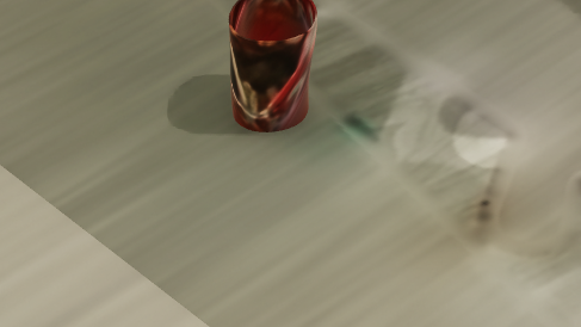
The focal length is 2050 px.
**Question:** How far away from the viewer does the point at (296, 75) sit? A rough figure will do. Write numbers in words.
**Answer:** one hundred forty-six centimetres

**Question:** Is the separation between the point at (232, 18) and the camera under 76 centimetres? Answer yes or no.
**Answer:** no

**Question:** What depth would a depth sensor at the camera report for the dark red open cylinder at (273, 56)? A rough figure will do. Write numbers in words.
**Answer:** one hundred forty-three centimetres

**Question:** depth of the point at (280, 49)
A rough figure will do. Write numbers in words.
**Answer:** one hundred forty-three centimetres

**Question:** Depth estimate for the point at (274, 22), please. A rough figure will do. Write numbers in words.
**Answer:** one hundred forty-nine centimetres

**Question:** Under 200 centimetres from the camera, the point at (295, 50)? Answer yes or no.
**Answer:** yes

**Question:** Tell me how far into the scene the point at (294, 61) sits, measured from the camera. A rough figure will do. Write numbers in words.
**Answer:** one hundred forty-four centimetres

